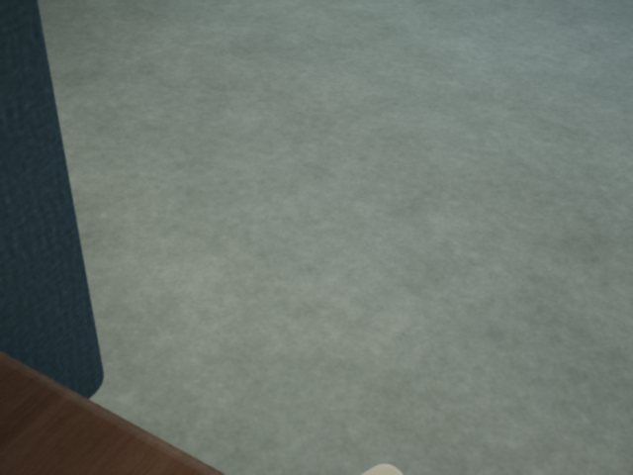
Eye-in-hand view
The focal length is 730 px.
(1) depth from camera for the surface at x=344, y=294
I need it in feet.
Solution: 4.8 feet.
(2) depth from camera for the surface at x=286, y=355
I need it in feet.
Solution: 4.3 feet.
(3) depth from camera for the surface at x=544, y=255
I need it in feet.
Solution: 5.2 feet.
